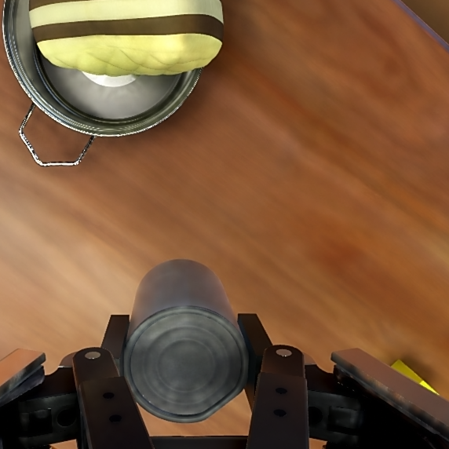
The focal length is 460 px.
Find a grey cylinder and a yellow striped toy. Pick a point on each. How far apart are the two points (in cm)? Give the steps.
Grey cylinder: at (174, 355), depth ≈ 15.6 cm
Yellow striped toy: at (125, 25), depth ≈ 18.8 cm
Difference in the image plane ≈ 12.8 cm
Depth difference = 18.8 - 15.6 = 3.2 cm
Straight-line distance = √(difference in the image plane² + depth difference²) = √(12.8² + 3.2²) = 13.2 cm
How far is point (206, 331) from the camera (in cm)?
15.4
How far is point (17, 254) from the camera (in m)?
0.28
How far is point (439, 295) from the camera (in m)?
0.29
